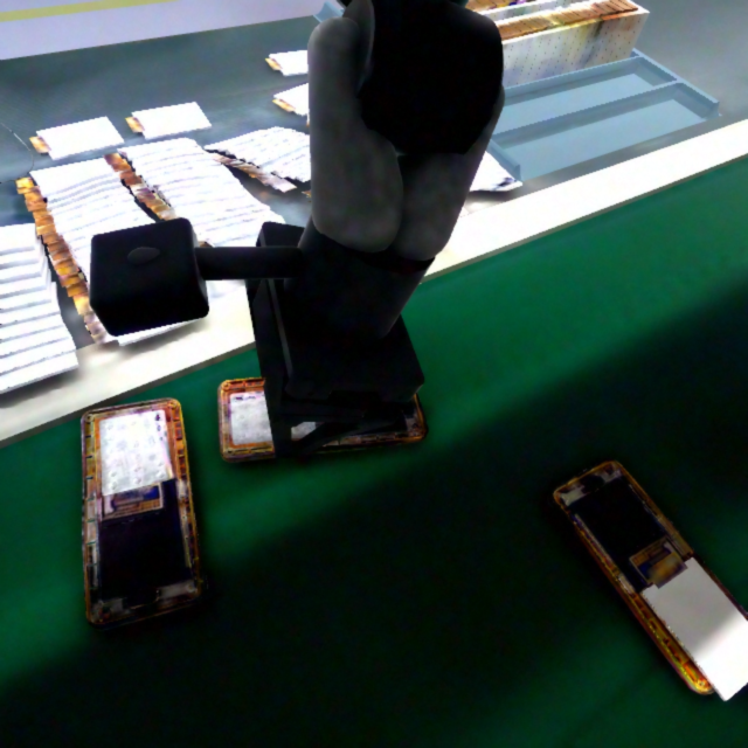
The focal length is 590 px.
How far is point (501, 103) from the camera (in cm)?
24.6
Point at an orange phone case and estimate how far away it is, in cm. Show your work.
Location: (150, 499)
Edge pixels: (82, 522), (192, 505)
Size in pixels = sqrt((192 - 82)**2 + (522 - 505)**2) = 111 px
True size ~ 5.5 cm
Distance from the camera = focal length * true size / size in pixels = 590 * 5.5 / 111 = 29.2 cm
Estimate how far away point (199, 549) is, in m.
0.301
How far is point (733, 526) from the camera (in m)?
0.358
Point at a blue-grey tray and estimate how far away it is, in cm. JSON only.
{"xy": [554, 140], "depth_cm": 58.1}
